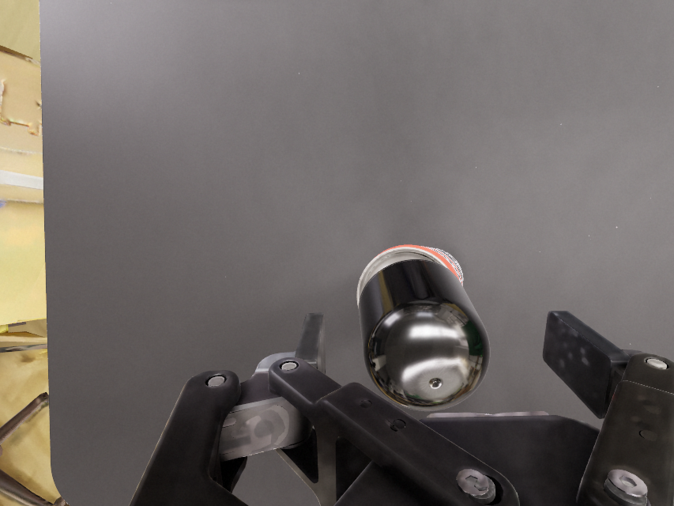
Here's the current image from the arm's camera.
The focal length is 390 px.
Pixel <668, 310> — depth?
10.8 inches

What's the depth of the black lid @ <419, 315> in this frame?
5.7 inches

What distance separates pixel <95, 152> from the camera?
17.5 inches

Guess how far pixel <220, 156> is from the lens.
15.4 inches

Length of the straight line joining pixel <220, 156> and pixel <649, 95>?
14.3 inches

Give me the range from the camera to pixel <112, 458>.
17.2 inches

